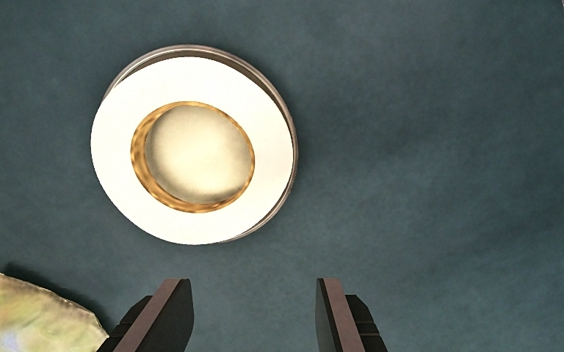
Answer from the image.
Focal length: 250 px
Gripper tips nearest to the spot at pixel (482,114) or the white tape roll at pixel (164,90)?
white tape roll
Work out whether, in its camera frame, the gripper shifts up or down to point straight at the spot at pixel (291,73).
up
How far across, left or right, is the spot at pixel (291,73) from the jaws in millimeters? Count right as positive.
16
Can you see if the spot at pixel (45,299) is left of the fingertips? Yes or no?
Yes.
